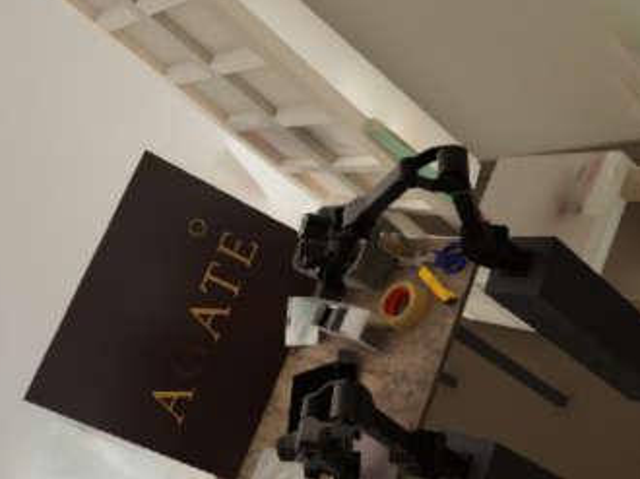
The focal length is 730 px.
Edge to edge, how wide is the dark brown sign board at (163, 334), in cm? 60 centimeters wide.
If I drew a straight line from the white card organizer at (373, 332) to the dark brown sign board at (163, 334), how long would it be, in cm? That's roughly 56 centimeters.
